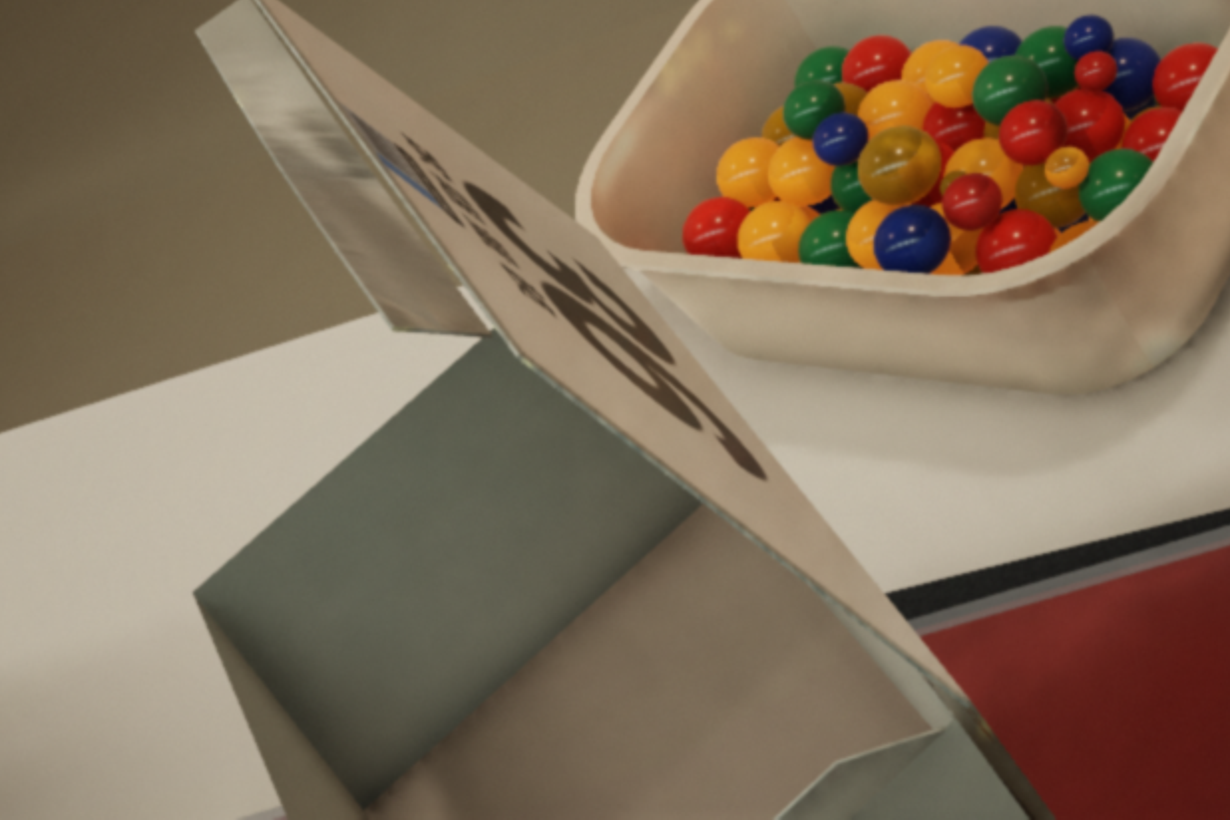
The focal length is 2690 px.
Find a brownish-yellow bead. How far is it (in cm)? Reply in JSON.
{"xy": [902, 176], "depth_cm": 61.2}
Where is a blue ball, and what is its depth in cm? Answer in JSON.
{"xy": [928, 233], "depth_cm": 59.3}
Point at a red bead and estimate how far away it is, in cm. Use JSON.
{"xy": [1037, 138], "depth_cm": 60.0}
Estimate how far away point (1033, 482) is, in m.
0.588
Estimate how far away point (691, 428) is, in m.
0.309
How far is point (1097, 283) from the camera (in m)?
0.569
